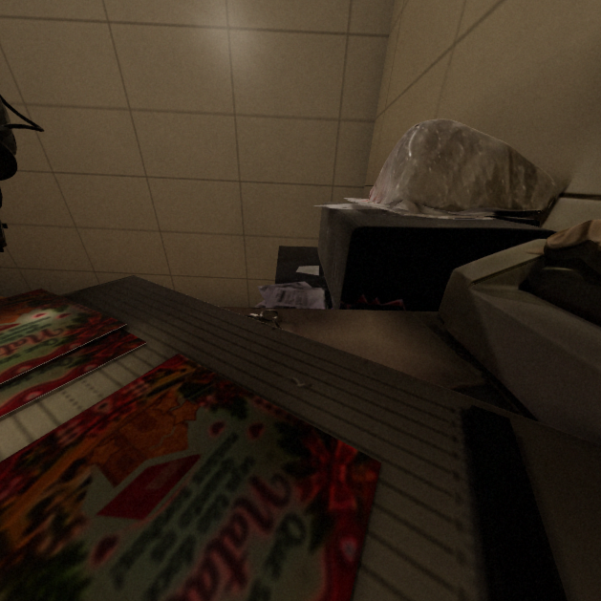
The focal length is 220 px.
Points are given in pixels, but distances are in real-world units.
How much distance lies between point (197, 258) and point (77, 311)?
166.3 cm

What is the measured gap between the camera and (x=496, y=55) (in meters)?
0.492

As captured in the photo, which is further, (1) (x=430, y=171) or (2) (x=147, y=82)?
(2) (x=147, y=82)

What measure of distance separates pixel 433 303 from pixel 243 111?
1570mm

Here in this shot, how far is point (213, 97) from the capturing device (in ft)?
4.284

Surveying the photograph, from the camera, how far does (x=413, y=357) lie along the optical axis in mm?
234

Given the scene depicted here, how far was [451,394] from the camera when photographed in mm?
145

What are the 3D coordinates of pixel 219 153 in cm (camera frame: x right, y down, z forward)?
(-51.1, -90.5, 142.3)

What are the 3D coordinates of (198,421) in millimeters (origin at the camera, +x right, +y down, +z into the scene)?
(-55, 66, 118)

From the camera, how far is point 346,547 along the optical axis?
0.256 feet

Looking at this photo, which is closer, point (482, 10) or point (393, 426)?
point (393, 426)

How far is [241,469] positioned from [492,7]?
93.1cm

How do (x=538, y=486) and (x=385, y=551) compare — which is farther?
(x=538, y=486)

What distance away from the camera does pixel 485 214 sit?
36.6cm

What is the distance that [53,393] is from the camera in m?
0.132

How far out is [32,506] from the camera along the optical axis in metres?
0.084

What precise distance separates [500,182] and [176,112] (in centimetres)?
169.0
